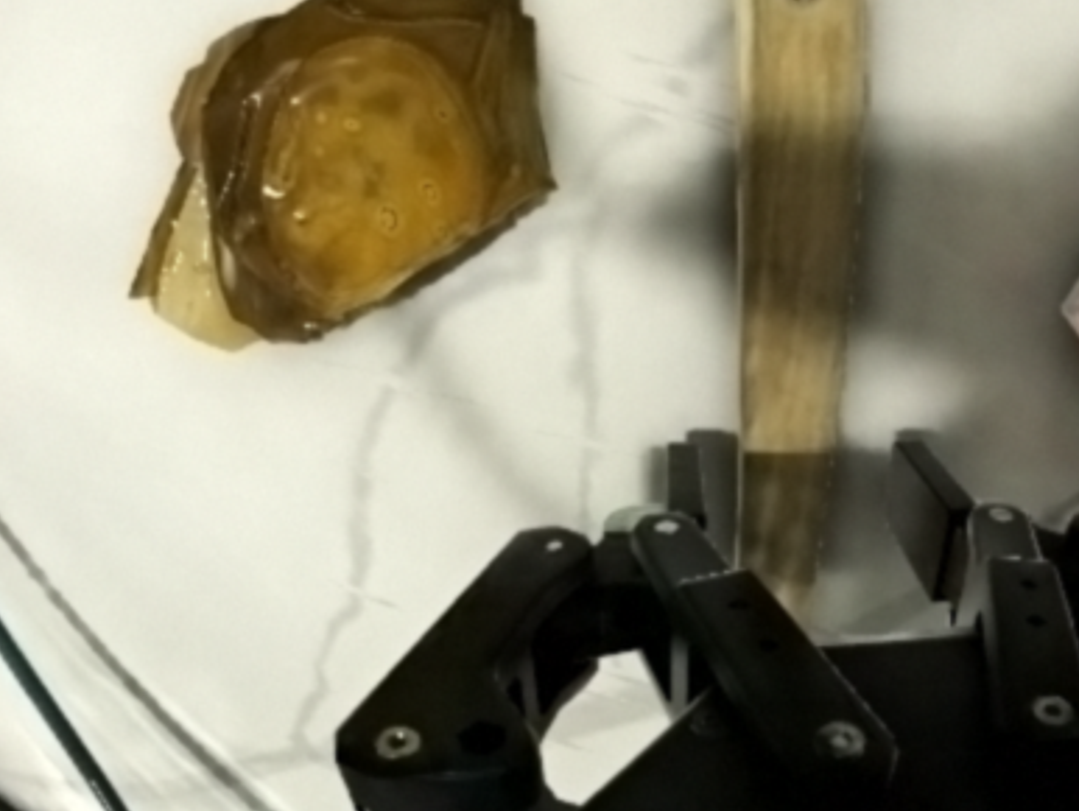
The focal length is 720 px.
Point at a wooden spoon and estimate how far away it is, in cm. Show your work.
Pixel: (778, 504)
Edges: (738, 275), (852, 275)
Size in pixels = 852 - 738 = 114 px
Actual size ≈ 2.6 cm
Depth = focal length · actual size / size in pixels = 720 · 2.6 / 114 = 16.4 cm
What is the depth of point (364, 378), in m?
0.173
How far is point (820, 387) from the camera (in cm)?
16.1
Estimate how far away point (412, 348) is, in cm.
17.0
